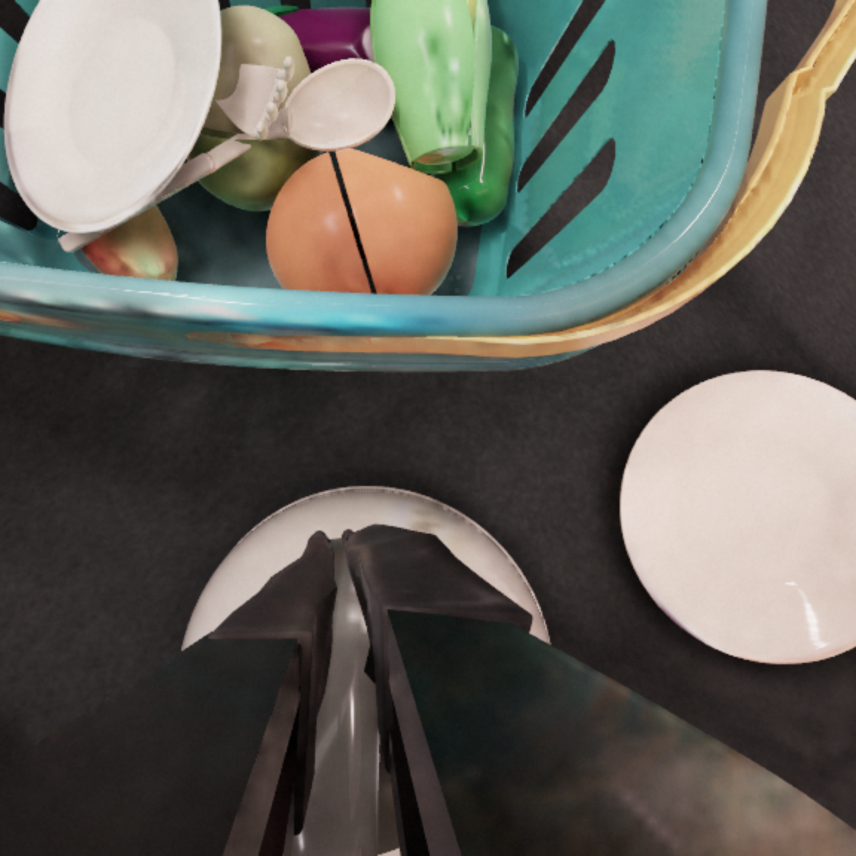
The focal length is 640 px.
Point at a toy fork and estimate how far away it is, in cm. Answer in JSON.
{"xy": [253, 83], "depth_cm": 19.9}
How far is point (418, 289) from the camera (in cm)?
20.6
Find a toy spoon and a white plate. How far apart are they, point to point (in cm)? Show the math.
Toy spoon: pixel (347, 97), depth ≈ 21.0 cm
White plate: pixel (801, 550), depth ≈ 22.2 cm
Gap across the image ≈ 21.7 cm
Depth gap = 22.2 - 21.0 = 1.2 cm
Total distance = √(gap across the image² + depth gap²) = √(21.7² + 1.2²) = 21.7 cm
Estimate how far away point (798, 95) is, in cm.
12.1
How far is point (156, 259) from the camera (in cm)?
22.4
